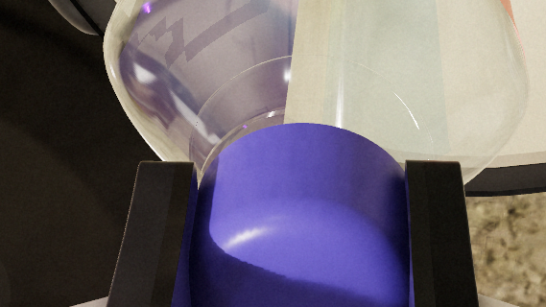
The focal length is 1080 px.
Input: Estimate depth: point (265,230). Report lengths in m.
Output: 0.131 meters
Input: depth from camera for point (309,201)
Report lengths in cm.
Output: 13.1 centimeters
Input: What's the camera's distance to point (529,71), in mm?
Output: 357 millimeters
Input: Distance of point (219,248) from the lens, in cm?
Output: 13.3 centimeters
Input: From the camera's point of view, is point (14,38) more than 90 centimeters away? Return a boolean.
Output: false
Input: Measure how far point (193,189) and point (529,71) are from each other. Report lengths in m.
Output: 0.236 meters
